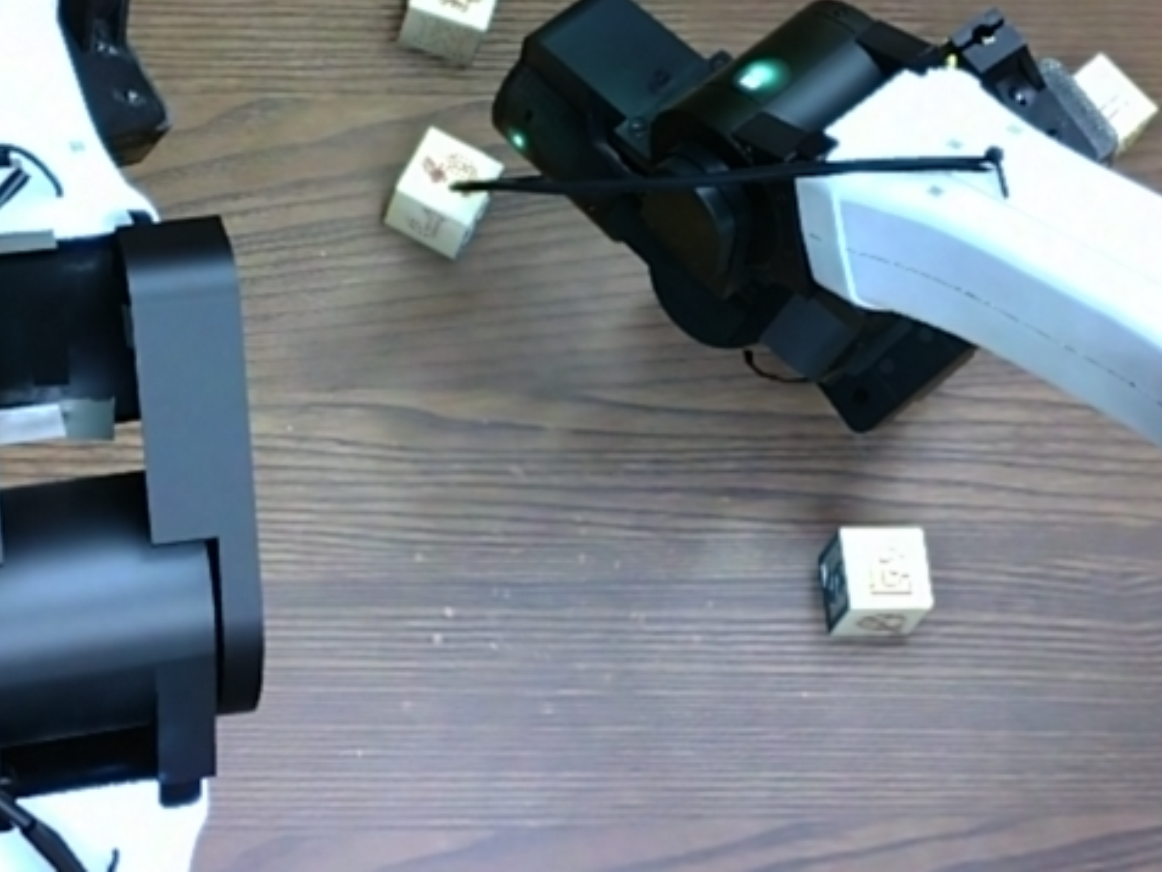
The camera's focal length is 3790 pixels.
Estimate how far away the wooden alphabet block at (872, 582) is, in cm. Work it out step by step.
Real size ≈ 4.1 cm
Edges: (820, 582), (930, 582)
Size in pixels = 930 - 820 = 110 px
Distance = focal length × real size / size in pixels = 3790 × 4.1 / 110 = 141.3 cm
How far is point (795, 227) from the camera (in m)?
1.134
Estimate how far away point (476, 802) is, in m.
1.296
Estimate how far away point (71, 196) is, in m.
0.918
